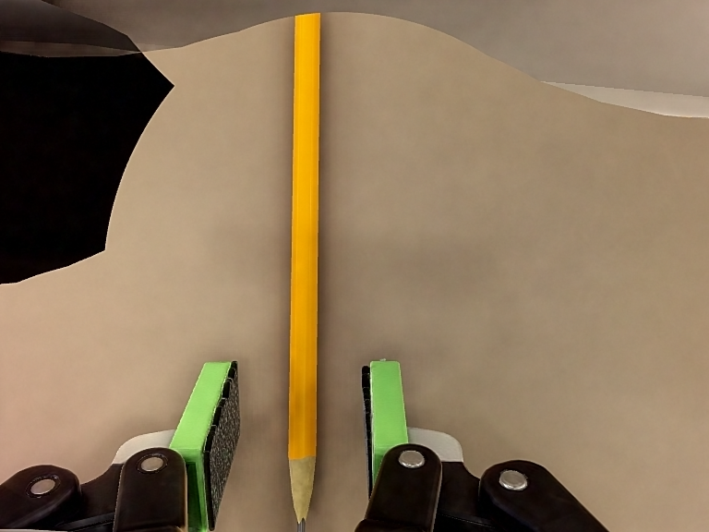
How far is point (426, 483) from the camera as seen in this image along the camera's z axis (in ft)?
0.395

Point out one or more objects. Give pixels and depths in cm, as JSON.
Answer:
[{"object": "yellow pencil", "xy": [303, 92], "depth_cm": 19.0}]

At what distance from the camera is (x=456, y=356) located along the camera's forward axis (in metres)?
0.186

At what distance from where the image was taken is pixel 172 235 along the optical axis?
0.191 m

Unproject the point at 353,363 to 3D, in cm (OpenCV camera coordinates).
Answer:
(0.0, 2.7, 18.6)

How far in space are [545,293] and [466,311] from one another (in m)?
0.023

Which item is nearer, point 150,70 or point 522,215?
point 150,70

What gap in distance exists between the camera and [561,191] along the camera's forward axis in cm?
19.3

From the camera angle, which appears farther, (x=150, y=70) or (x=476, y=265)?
(x=476, y=265)

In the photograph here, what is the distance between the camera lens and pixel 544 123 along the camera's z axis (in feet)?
0.642

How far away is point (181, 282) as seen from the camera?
0.189 meters

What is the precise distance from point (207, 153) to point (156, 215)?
2.3cm

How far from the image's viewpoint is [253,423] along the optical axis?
0.602ft

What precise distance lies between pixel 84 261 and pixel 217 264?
3.8 centimetres

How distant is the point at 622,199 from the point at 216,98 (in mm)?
123

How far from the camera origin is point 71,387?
18.5 centimetres

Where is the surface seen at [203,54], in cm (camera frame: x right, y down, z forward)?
(-4.6, -6.4, 19.9)
